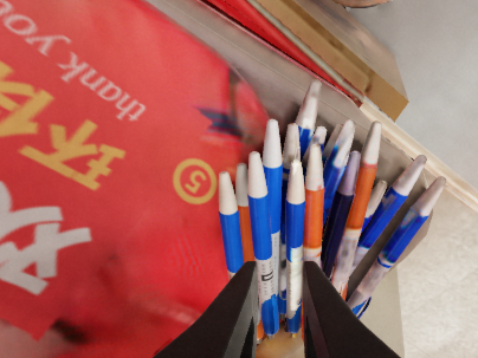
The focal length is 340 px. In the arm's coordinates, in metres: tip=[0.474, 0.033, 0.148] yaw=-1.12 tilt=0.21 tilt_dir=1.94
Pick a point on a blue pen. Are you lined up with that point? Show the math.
Blue pen: pixel (259, 228)
Going straight down, the gripper lands at: (315, 171)
Error right in the image ≈ -0.024 m
Error up in the image ≈ -0.027 m
Image right, in the arm's axes = (cos(yaw), sin(yaw)) = (cos(-1.12), sin(-1.12)) = (0.436, -0.900)
Image up, in the arm's axes = (-sin(yaw), cos(yaw)) = (0.900, 0.436)
Move = error right × image right + error up × image up = -0.024 × (0.436, -0.900) + (-0.027) × (0.900, 0.436) = (-0.035, 0.010) m
Target = tip + move = (0.474, 0.033) + (-0.035, 0.010) = (0.439, 0.043) m
Length of the move = √((-0.035)² + 0.010²) = 0.036 m
Lined up (within 0.02 m)? 0.036 ≥ 0.02, so no
